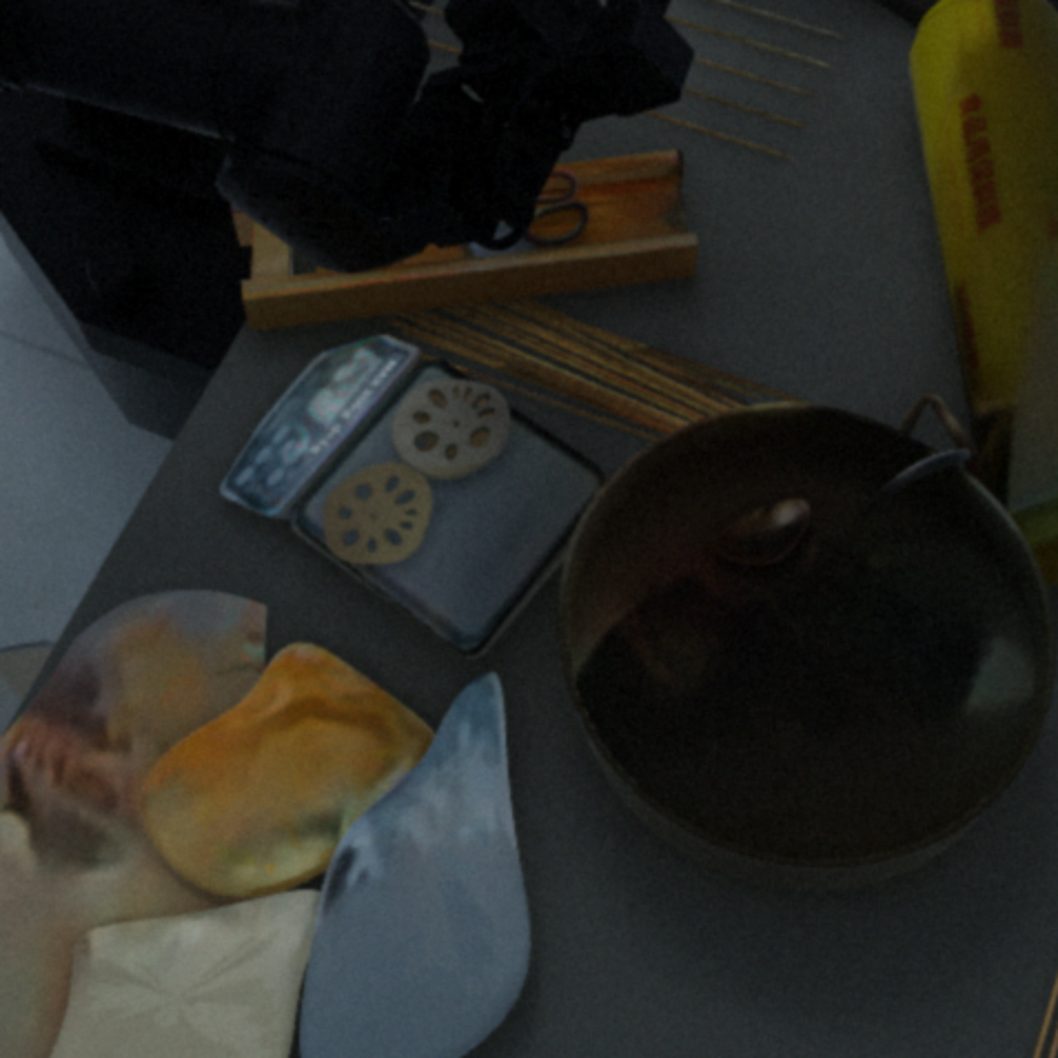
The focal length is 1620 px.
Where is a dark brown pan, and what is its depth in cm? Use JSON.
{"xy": [804, 626], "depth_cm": 99.2}
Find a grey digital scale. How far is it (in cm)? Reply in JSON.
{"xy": [531, 495], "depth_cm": 105.2}
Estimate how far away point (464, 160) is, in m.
0.852
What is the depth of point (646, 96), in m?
0.825
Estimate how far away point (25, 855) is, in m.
1.001
